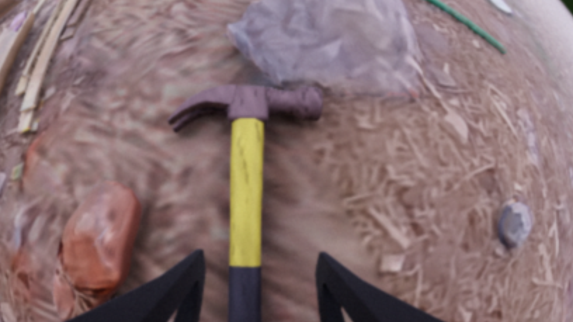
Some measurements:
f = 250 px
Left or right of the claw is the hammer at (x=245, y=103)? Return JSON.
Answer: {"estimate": "left"}
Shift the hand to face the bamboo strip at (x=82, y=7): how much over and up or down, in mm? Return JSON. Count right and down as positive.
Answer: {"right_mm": -243, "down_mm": -204}
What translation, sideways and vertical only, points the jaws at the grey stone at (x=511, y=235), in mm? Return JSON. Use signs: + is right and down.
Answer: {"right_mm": 232, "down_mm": 27}
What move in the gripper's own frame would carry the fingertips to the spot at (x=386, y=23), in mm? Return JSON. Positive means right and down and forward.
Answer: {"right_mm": 97, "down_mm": -129, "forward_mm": 101}
